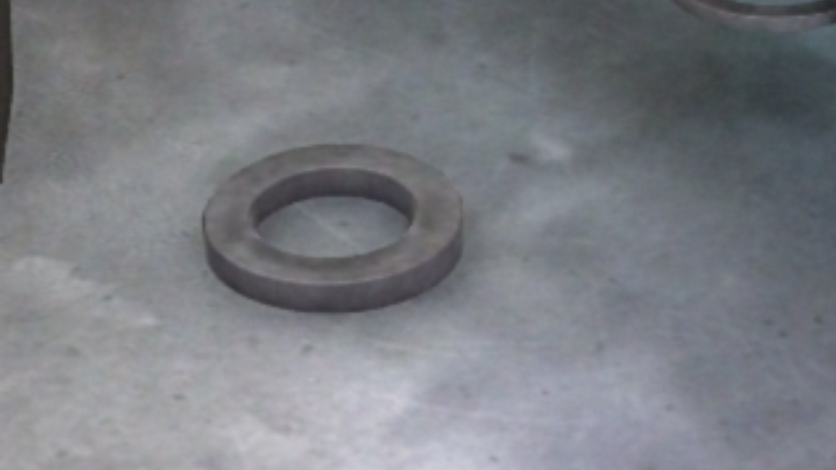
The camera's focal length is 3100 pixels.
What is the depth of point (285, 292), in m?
0.512
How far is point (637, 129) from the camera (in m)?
0.565
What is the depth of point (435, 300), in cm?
51.8
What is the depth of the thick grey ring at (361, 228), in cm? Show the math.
Actual span ≈ 4.4 cm
Opposite edges: (203, 228), (465, 228)
Apparent span = 465 − 203 = 262 px
Depth = focal length × actual span ÷ apparent span = 3100 × 4.4 ÷ 262 = 52.1 cm
